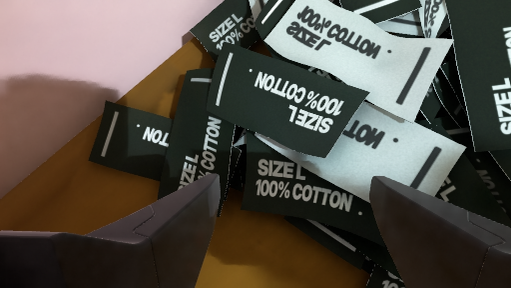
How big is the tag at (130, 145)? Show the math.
Actual span ≈ 4.4 cm
Endpoints: (123, 171), (140, 110)
Span in the image = √((140 − 123)² + (171 − 110)²) = 63 px
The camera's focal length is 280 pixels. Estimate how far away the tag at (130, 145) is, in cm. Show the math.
Distance from the camera = focal length × actual span / span in the image = 280 × 4.4 / 63 = 19.6 cm
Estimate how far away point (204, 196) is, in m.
0.088
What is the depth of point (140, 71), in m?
0.216
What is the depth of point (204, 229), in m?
0.090
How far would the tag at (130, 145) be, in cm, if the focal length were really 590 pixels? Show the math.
Distance from the camera = focal length × actual span / span in the image = 590 × 4.4 / 63 = 41.2 cm
